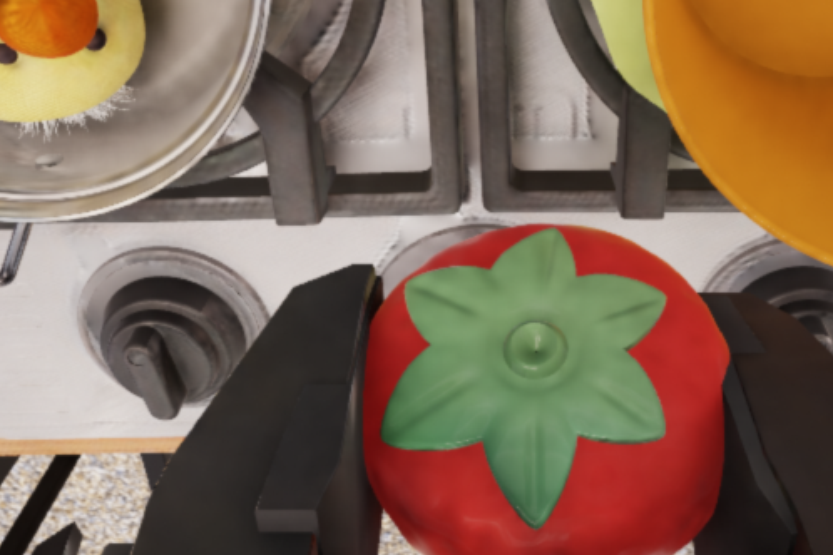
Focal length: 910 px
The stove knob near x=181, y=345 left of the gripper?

Yes.

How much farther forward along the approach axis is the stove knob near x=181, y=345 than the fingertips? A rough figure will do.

9 centimetres.

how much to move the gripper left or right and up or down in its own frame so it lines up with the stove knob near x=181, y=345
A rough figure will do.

8 centimetres left, 6 centimetres down.

